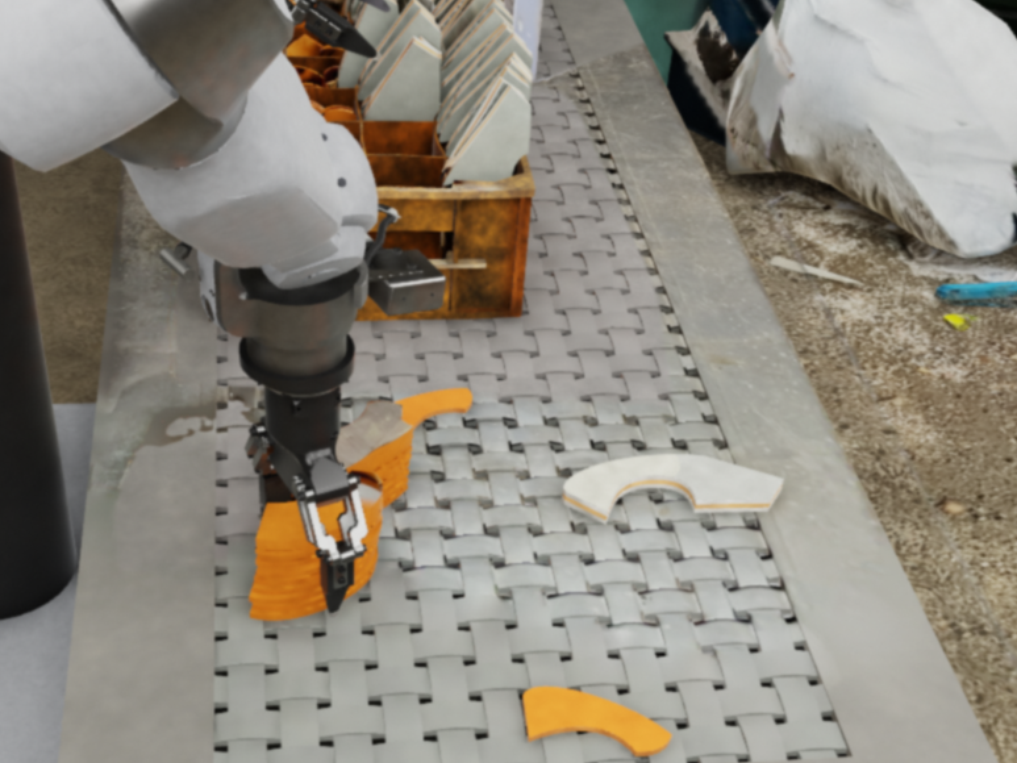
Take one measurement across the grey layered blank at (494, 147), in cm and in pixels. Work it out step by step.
Physical span ≈ 4.7 cm
Edges: (472, 131), (515, 163)
Span in the image = √((515 - 472)² + (163 - 131)²) = 54 px
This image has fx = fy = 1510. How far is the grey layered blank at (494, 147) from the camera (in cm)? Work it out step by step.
Distance from the camera = focal length × physical span / span in the image = 1510 × 4.7 / 54 = 131.4 cm
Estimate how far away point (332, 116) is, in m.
1.385
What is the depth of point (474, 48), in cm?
138.5
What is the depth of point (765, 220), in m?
2.292
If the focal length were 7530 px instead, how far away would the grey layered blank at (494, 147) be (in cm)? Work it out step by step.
Distance from the camera = focal length × physical span / span in the image = 7530 × 4.7 / 54 = 655.4 cm
